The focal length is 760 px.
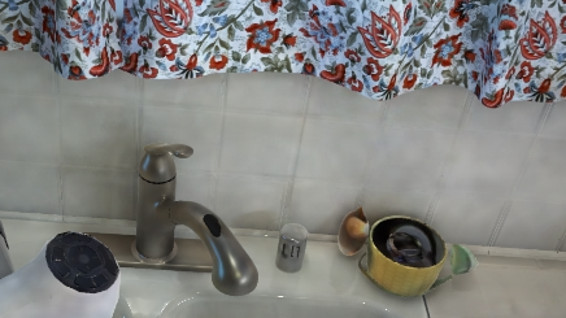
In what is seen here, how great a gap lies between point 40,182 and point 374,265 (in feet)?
1.642

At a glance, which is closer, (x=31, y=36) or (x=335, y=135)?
(x=31, y=36)

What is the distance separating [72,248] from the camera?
2.225ft

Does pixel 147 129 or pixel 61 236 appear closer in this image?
pixel 61 236

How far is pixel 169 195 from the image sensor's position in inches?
39.84

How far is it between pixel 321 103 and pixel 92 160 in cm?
33.5

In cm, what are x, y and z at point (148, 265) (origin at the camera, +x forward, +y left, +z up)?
(108.1, 19.3, -15.3)

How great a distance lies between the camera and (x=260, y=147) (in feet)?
3.520

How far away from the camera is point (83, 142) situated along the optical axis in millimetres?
1053

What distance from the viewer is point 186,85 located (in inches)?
39.56

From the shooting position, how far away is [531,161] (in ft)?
3.645

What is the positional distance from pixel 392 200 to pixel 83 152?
45.9 centimetres

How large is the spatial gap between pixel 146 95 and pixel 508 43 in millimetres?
461

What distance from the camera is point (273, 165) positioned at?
1.094 meters

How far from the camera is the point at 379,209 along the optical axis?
115.4 cm

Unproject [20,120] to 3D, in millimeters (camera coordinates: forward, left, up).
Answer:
(1026, 361, 54)

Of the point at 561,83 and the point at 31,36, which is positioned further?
the point at 561,83

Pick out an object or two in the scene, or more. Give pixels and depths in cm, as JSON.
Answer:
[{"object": "brown hollow shell", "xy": [356, 231], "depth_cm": 111.5}, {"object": "faucet", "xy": [155, 216], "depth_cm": 101.0}]
